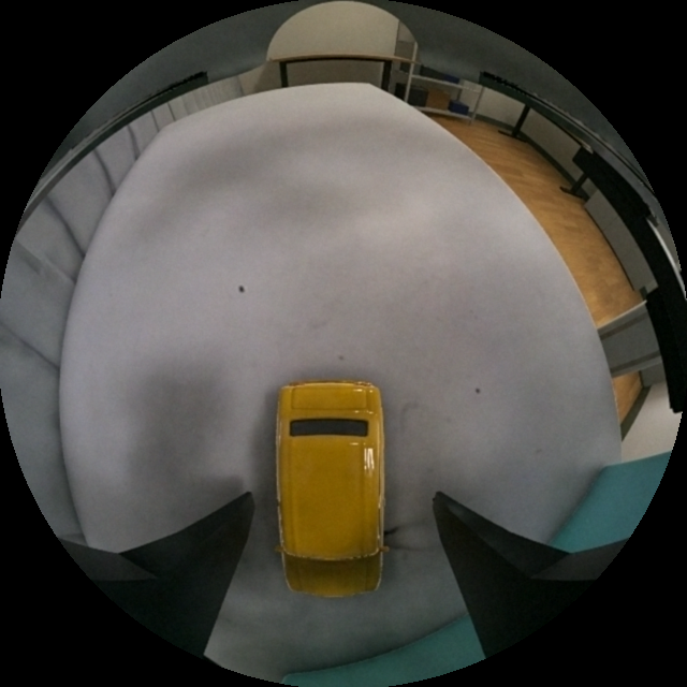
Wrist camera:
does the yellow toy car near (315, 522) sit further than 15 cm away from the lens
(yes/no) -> no
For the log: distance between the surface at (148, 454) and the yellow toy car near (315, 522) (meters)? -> 0.11 m or so.
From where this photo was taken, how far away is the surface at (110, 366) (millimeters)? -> That's 111 mm.
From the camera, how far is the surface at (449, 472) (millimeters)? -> 101 mm.
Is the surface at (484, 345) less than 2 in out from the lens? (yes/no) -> no
